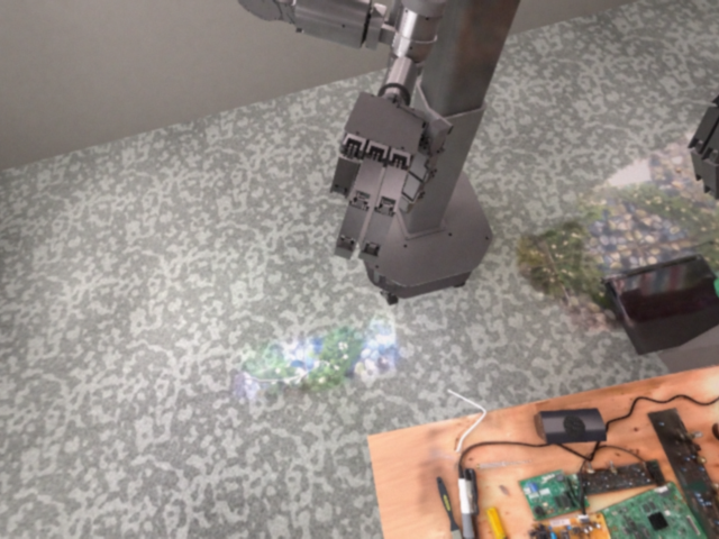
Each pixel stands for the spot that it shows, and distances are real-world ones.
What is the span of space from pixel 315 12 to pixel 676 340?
76.37 inches

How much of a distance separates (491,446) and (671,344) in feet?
4.164

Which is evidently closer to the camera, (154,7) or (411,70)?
(411,70)

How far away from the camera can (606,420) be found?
35.54 inches

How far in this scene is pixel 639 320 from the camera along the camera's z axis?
1.663 meters

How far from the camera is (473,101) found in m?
0.855

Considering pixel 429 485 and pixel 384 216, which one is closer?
pixel 384 216

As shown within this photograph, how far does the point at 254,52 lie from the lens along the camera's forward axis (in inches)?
77.90

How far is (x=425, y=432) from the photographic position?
903mm

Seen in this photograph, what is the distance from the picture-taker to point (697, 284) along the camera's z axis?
1.717m

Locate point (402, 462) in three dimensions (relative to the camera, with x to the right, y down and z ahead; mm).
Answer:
(105, 471, 882)

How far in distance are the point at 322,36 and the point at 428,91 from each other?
0.378m

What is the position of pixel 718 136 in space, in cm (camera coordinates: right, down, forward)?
(45.0, -16.8, 47.1)

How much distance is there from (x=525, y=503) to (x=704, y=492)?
395mm

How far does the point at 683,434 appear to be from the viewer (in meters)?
0.884

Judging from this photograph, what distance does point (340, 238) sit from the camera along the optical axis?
444 millimetres

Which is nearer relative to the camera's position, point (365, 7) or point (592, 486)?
point (365, 7)
